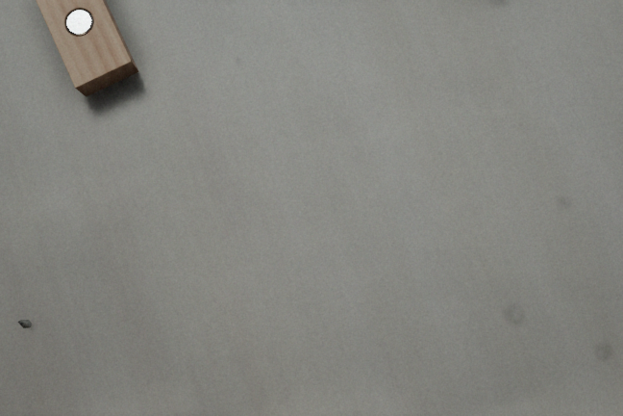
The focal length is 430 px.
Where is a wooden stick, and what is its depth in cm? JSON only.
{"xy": [99, 62], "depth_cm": 12.0}
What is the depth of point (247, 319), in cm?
11.9
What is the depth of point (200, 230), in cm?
12.2
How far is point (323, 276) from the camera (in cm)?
12.0
